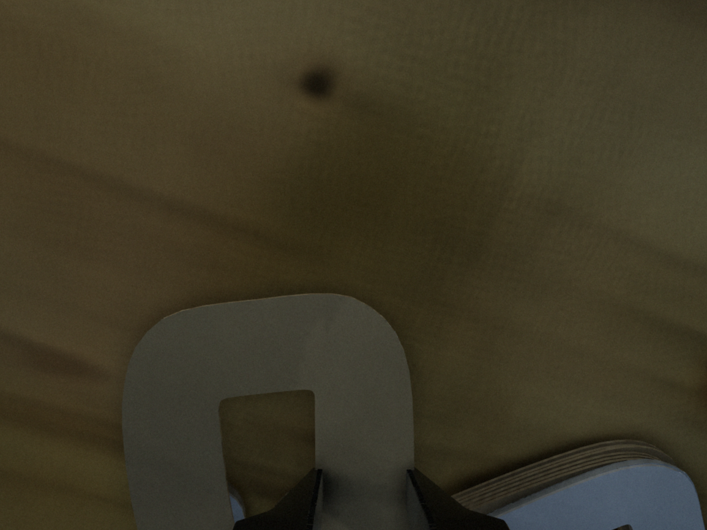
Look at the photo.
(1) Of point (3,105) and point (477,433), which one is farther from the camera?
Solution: point (477,433)
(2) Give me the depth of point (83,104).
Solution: 120 millimetres
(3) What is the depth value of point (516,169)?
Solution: 129 millimetres
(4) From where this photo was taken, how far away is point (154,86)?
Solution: 119 millimetres
